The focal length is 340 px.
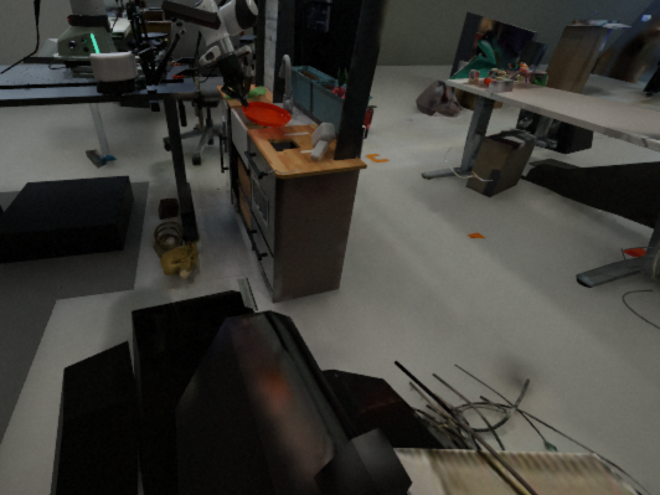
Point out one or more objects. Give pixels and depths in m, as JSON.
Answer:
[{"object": "gray cabinet door", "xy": [223, 138], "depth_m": 1.578}, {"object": "red oval bowl", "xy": [274, 113], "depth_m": 1.259}]

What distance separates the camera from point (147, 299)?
4.088ft

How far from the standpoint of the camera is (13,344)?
1004 millimetres

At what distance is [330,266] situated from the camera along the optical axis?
52.82 inches

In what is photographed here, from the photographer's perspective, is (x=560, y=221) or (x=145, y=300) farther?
(x=560, y=221)

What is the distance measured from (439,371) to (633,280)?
1137 millimetres

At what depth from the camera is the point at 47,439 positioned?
0.830 meters

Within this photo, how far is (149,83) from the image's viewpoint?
101.3 cm

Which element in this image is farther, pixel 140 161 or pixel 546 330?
pixel 140 161

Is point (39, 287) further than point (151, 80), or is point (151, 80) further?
point (39, 287)

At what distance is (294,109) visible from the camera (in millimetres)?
1470

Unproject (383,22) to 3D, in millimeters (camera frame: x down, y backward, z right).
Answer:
(-574, -874, 128)

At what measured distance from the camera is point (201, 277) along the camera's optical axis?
1385 millimetres

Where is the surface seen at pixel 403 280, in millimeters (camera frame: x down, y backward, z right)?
(136, -1551, 291)

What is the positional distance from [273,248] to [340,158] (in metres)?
0.380

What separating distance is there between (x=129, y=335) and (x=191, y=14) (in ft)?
3.409

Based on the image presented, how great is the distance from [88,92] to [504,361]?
1.661 m

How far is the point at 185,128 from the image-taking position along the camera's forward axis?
2779 millimetres
